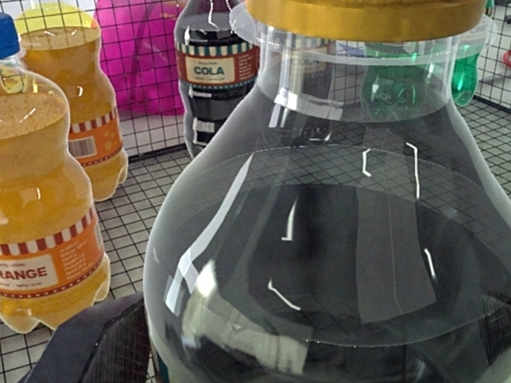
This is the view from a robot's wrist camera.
**Question:** hmm, the orange drink bottle at pixel (14,187)... left of my hand or right?
**Answer:** Left.

